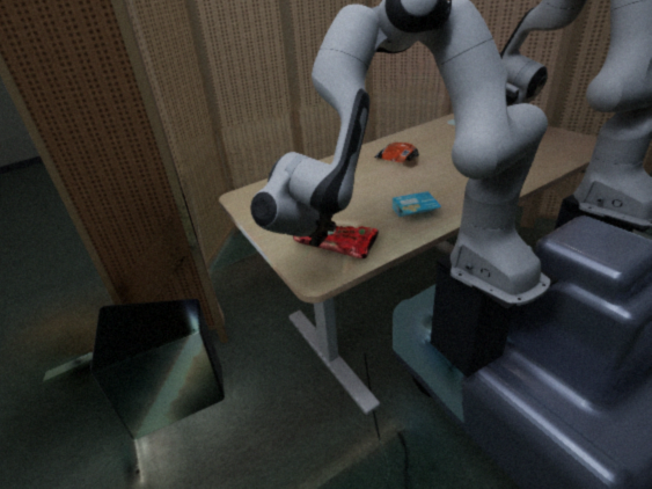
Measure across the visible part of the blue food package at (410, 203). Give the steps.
True size ≈ 13.0 cm
Endpoints: (392, 207), (435, 199)
Size in the image = √((435 − 392)² + (207 − 199)²) = 44 px
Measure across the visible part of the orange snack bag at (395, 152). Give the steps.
True size ≈ 16.1 cm
Endpoints: (377, 152), (419, 152)
Size in the image = 419 − 377 = 42 px
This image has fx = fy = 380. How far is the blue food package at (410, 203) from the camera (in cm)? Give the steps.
Distance = focal length × true size / size in the image = 380 × 13.0 / 44 = 112.3 cm
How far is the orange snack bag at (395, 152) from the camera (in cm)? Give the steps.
Distance = focal length × true size / size in the image = 380 × 16.1 / 42 = 145.7 cm
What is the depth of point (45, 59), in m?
1.170
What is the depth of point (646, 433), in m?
0.913
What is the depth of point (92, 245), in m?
1.526
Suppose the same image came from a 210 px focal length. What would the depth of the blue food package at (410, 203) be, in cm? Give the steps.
Distance = focal length × true size / size in the image = 210 × 13.0 / 44 = 62.0 cm
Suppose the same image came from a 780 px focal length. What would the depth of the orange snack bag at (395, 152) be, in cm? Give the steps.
Distance = focal length × true size / size in the image = 780 × 16.1 / 42 = 299.0 cm
